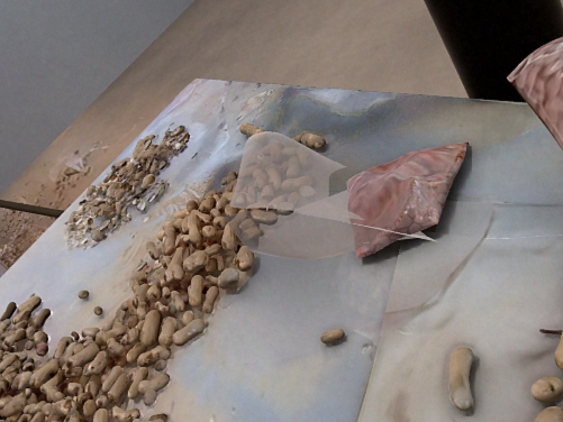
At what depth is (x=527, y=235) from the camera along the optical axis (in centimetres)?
51.1

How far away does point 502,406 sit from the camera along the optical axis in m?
0.421

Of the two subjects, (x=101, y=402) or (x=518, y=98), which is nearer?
(x=101, y=402)

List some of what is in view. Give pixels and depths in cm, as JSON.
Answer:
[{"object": "single peanut", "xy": [461, 358], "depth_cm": 44.5}]

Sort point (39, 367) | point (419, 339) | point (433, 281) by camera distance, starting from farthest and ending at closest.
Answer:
point (39, 367)
point (433, 281)
point (419, 339)

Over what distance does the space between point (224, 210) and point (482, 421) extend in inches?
15.44

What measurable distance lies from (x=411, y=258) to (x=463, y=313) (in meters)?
0.081

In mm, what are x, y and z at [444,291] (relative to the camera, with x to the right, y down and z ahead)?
(134, 66, 513)

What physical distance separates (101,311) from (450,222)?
445 mm

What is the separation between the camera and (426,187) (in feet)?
1.821

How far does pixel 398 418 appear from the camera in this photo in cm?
45.1

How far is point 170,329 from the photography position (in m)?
0.645

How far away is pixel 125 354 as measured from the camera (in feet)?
2.182

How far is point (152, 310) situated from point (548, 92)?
0.444 meters

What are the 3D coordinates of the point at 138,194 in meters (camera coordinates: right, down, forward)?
(-0.220, -0.025, 0.909)

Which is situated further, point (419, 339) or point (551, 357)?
point (419, 339)

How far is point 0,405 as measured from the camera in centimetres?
66.3

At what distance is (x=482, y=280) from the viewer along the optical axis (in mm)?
502
